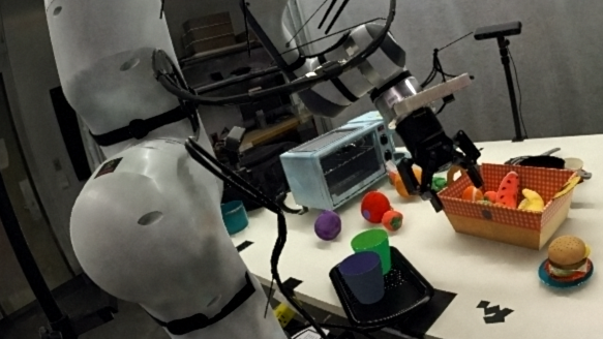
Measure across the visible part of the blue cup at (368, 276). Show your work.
True span ≈ 6.6 cm
Endpoints: (345, 280), (382, 274)
Span in the image = √((382 - 345)² + (280 - 274)²) = 37 px
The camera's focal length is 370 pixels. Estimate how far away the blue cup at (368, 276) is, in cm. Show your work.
Depth = focal length · true span / span in the image = 370 · 6.6 / 37 = 66.0 cm
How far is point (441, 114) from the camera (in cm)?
184.0
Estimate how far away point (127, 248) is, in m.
0.186
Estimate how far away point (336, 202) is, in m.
1.077
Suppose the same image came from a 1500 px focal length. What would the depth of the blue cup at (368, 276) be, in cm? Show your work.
Depth = focal length · true span / span in the image = 1500 · 6.6 / 37 = 267.6 cm
